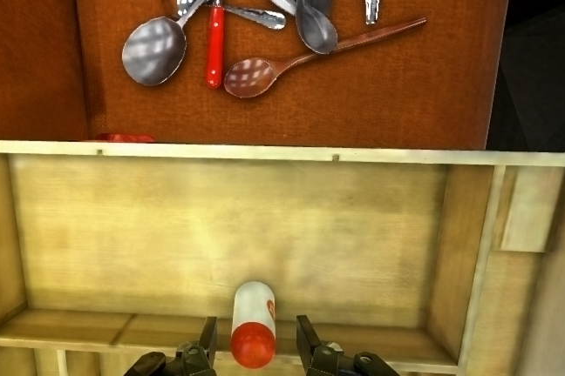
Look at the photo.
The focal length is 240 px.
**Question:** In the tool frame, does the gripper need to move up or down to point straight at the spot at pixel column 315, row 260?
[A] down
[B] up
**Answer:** [B] up

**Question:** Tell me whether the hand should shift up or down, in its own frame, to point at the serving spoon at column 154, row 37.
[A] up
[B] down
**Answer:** [A] up

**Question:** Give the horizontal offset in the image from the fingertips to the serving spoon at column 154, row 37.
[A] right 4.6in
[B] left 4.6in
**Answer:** [B] left 4.6in

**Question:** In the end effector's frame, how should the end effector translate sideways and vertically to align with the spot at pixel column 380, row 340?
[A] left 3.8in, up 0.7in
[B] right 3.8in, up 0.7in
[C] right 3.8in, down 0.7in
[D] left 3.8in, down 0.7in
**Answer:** [C] right 3.8in, down 0.7in

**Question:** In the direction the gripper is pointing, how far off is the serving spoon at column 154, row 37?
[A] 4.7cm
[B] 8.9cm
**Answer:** [B] 8.9cm

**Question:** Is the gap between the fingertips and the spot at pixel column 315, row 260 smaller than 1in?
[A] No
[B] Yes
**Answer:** [A] No

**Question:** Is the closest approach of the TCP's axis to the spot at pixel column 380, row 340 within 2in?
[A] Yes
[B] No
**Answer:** [B] No

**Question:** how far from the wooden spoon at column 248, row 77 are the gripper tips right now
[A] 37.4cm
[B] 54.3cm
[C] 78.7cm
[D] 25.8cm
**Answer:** [D] 25.8cm

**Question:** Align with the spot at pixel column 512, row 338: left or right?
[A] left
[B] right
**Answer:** [B] right

